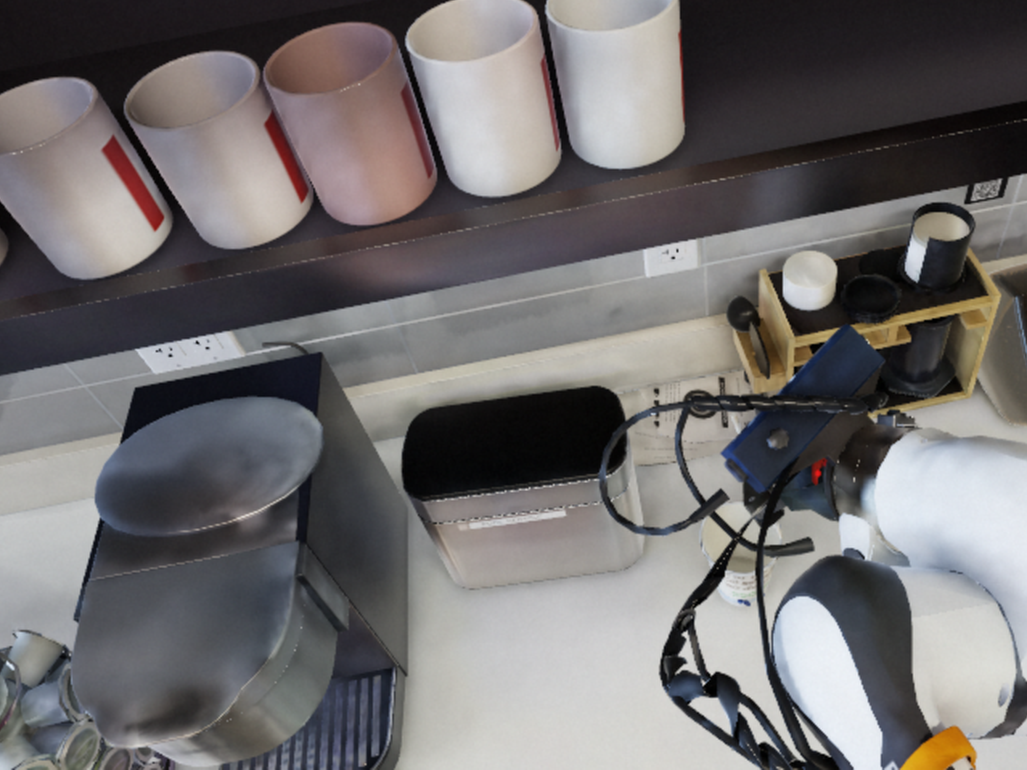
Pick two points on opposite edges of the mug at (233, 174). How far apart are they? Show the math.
Real size ≈ 12.3 cm
Edges: (176, 59), (267, 242)
Size in the image = sqrt((267 - 176)^2 + (242 - 59)^2) = 204 px
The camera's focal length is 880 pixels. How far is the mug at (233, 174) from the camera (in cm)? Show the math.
Depth = focal length * real size / size in the image = 880 * 12.3 / 204 = 53.1 cm
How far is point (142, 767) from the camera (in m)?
0.911
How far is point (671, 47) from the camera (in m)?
0.525
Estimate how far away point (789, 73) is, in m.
0.625
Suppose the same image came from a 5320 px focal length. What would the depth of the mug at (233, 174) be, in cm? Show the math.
Depth = focal length * real size / size in the image = 5320 * 12.3 / 204 = 320.8 cm
